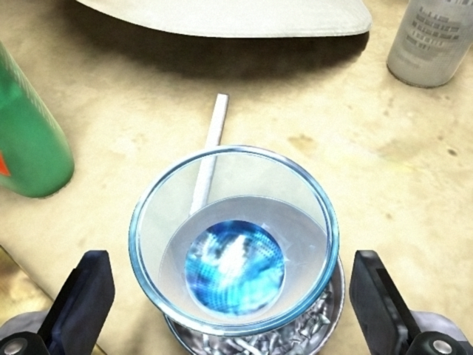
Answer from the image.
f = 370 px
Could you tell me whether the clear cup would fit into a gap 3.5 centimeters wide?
No.
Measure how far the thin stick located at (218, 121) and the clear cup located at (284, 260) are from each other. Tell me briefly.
About 12.0 centimeters apart.
